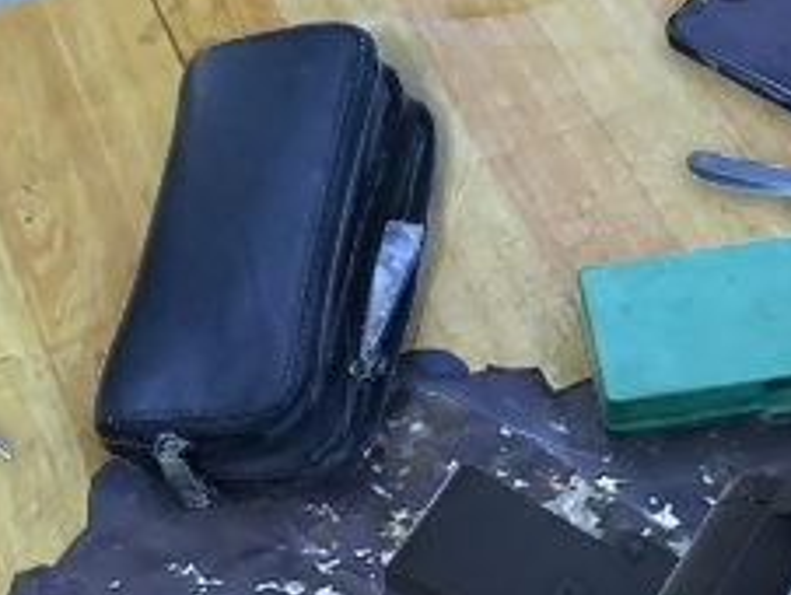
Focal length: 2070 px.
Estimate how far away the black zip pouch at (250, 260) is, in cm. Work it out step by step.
Actual span ~ 11.8 cm
Edges: (147, 232), (412, 306)
Span in pixels = sqrt((412 - 147)**2 + (306 - 232)**2) = 275 px
Depth = focal length * actual span / span in pixels = 2070 * 11.8 / 275 = 88.8 cm
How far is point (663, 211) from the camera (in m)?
0.910
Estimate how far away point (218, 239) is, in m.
0.870
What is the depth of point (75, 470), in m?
0.870
